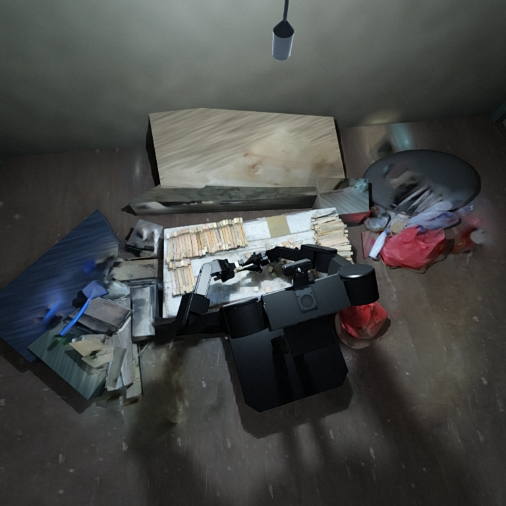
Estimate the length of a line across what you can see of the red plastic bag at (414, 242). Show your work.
Actual span ≈ 31.1 cm
Edge pixels: (411, 268), (417, 224)
Span in pixels = √((417 − 411)² + (268 − 224)²) = 44 px
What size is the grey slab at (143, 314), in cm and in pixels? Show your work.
Actual span ≈ 28.7 cm
Edge pixels: (143, 288), (143, 335)
Span in pixels = 335 − 288 = 47 px
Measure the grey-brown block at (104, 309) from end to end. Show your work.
Actual span ≈ 22.2 cm
Edge pixels: (88, 303), (125, 317)
Span in pixels = √((125 − 88)² + (317 − 303)²) = 40 px
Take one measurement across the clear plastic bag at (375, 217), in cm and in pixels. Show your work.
Actual span ≈ 18.3 cm
Edge pixels: (369, 229), (382, 207)
Span in pixels = √((382 − 369)² + (229 − 207)²) = 26 px
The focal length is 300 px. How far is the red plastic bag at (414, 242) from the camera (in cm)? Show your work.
Depth = focal length × actual span / span in pixels = 300 × 31.1 / 44 = 212.0 cm
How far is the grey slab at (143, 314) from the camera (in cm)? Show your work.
Depth = focal length × actual span / span in pixels = 300 × 28.7 / 47 = 183.2 cm
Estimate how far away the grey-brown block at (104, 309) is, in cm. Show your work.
Depth = focal length × actual span / span in pixels = 300 × 22.2 / 40 = 166.5 cm
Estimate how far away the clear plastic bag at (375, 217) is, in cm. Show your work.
Depth = focal length × actual span / span in pixels = 300 × 18.3 / 26 = 211.2 cm
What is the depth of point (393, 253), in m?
2.05
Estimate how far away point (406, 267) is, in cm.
212.7
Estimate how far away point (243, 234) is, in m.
1.78
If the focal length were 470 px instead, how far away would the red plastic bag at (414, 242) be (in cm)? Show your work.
Depth = focal length × actual span / span in pixels = 470 × 31.1 / 44 = 332.2 cm
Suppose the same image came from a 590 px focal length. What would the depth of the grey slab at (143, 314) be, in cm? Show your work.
Depth = focal length × actual span / span in pixels = 590 × 28.7 / 47 = 360.3 cm
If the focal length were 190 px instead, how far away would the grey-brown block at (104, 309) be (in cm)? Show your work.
Depth = focal length × actual span / span in pixels = 190 × 22.2 / 40 = 105.5 cm
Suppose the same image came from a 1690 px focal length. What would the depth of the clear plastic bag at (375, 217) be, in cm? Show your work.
Depth = focal length × actual span / span in pixels = 1690 × 18.3 / 26 = 1189.5 cm
